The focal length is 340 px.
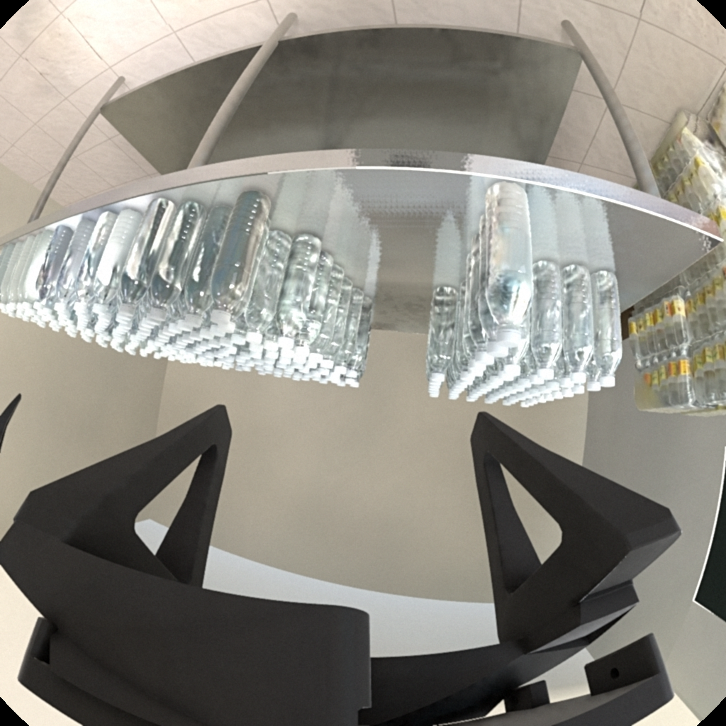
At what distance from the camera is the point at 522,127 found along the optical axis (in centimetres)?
86.9

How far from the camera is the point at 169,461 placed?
0.074 meters

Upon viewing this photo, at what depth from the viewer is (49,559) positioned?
3.3cm

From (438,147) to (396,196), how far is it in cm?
87.3

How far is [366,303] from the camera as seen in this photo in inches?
34.11

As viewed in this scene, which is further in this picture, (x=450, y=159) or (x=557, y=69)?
(x=557, y=69)

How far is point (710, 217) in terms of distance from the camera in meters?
0.624

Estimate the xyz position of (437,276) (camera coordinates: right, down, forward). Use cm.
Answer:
(15.7, -18.2, 69.3)

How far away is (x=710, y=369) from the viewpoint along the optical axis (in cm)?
68.0

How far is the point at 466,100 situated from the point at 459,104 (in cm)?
2.9

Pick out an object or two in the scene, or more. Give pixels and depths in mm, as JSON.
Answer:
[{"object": "filled water bottle", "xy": [573, 308], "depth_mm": 502}, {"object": "wrapped pack", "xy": [645, 339], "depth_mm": 1037}]

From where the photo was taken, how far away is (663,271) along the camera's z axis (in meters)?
0.437

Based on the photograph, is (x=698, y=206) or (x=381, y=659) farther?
(x=698, y=206)

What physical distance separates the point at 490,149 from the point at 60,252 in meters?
1.377

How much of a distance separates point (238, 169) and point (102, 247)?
34.0 cm

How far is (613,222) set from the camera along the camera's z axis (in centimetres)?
37.4

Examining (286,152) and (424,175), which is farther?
(286,152)

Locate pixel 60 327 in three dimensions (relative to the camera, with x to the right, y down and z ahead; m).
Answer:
(-0.989, -0.117, 0.797)
